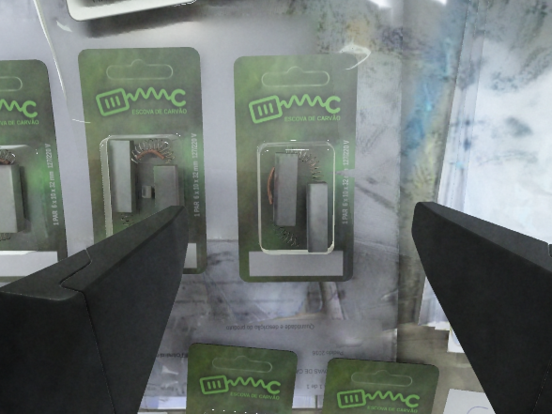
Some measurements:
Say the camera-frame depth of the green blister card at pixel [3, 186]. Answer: 167 millimetres
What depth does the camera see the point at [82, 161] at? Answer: 178 millimetres
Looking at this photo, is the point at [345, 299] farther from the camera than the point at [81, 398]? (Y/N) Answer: Y
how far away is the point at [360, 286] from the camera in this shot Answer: 193 millimetres
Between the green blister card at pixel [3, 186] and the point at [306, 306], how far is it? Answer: 151 millimetres
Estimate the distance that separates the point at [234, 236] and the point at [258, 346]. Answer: 59 millimetres
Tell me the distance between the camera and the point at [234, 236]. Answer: 187 millimetres
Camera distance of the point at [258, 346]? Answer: 198 millimetres
